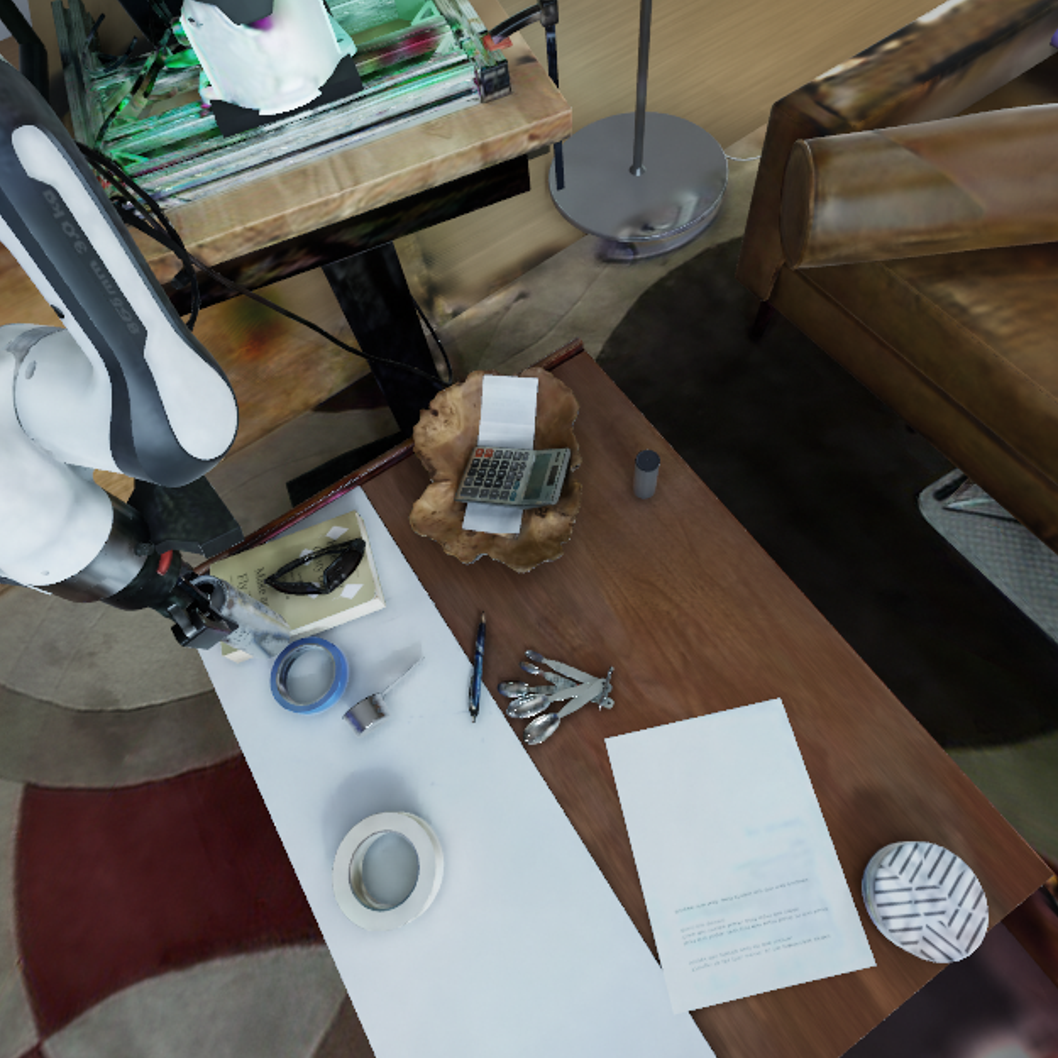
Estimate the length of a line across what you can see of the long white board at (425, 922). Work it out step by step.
Actual size ≈ 29.7 cm
Edge pixels: (340, 975), (575, 829)
Size in the image = sqrt((575 - 340)^2 + (975 - 829)^2) = 277 px
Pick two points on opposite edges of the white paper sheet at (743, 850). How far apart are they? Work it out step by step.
Actual size ≈ 21.4 cm
Edge pixels: (639, 877), (827, 830)
Size in the image = sqrt((827 - 639)^2 + (877 - 830)^2) = 194 px
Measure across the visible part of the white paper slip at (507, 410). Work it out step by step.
Actual size ≈ 9.8 cm
Edge pixels: (505, 446), (510, 377)
Size in the image = sqrt((510 - 505)^2 + (446 - 377)^2) = 69 px
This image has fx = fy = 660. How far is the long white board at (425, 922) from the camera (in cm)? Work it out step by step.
Distance from the camera = focal length * actual size / size in the image = 660 * 29.7 / 277 = 70.8 cm
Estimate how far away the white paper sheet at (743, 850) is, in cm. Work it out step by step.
Distance from the camera = focal length * actual size / size in the image = 660 * 21.4 / 194 = 72.8 cm
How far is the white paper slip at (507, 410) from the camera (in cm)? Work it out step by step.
Distance from the camera = focal length * actual size / size in the image = 660 * 9.8 / 69 = 93.7 cm
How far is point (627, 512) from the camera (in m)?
0.905
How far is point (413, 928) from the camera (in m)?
0.729
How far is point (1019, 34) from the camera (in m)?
1.062
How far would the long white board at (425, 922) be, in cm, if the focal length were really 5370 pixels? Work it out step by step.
Distance from the camera = focal length * actual size / size in the image = 5370 * 29.7 / 277 = 575.8 cm
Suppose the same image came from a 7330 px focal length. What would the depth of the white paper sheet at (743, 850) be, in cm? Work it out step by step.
Distance from the camera = focal length * actual size / size in the image = 7330 * 21.4 / 194 = 808.6 cm
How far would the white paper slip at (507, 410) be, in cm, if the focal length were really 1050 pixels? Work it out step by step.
Distance from the camera = focal length * actual size / size in the image = 1050 * 9.8 / 69 = 149.1 cm
